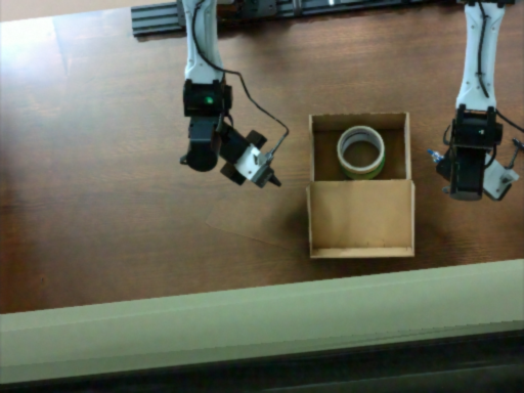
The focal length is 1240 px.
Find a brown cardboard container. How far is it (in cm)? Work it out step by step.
Pixel: (335, 207)
Opposite edges: (360, 113), (360, 257)
Apparent size = 257 - 113 = 144 px
Real size: about 28.1 cm
Depth = focal length * real size / apparent size = 1240 * 28.1 / 144 = 242.0 cm
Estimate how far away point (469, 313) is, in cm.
105.9
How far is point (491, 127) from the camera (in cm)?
207.9
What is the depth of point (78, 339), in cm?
107.9
